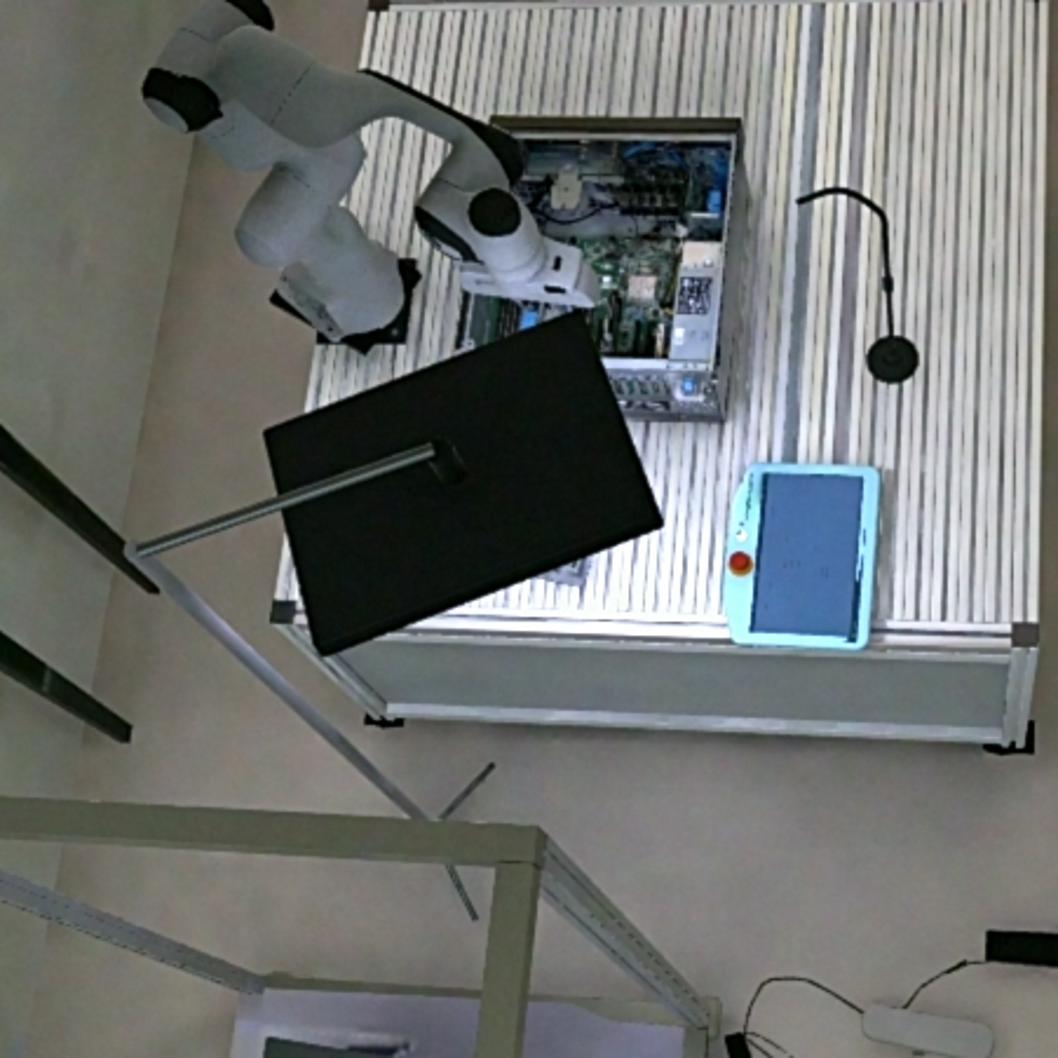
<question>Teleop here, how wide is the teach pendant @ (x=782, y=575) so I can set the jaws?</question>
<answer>Roughly 0.23 meters.</answer>
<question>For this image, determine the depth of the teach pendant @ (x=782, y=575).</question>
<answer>Roughly 2.88 meters.</answer>
